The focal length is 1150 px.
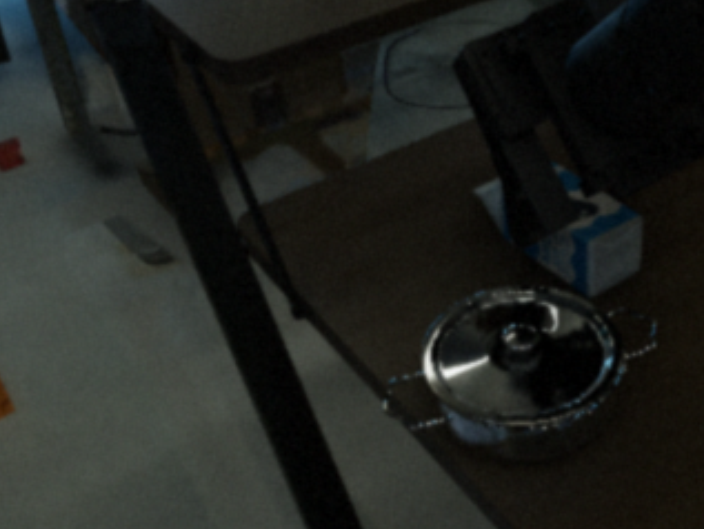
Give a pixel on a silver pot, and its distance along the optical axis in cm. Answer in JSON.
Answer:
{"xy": [571, 434], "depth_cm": 53.1}

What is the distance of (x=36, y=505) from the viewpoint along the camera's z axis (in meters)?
1.52

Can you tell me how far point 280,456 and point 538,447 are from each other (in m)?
0.23

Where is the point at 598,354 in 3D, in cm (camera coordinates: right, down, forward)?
(12.0, 4.4, 55.1)

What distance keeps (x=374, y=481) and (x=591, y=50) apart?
3.372 ft

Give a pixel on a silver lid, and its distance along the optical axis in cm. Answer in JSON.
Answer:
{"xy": [469, 356], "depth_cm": 55.9}

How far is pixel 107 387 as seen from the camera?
167.1 cm

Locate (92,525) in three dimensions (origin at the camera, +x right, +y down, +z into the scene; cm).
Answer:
(-31.9, 32.2, 147.9)

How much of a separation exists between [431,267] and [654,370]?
0.492 ft

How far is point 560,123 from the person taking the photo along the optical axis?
0.54 meters

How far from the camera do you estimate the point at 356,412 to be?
5.159ft

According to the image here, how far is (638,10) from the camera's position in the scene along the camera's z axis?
0.48 m

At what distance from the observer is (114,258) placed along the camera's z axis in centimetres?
190.8

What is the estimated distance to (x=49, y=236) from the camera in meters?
1.98

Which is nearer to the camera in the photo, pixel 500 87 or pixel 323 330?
pixel 500 87

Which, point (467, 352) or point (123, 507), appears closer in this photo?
point (467, 352)

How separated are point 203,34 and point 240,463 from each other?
3.130 ft

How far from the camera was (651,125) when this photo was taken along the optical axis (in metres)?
0.53
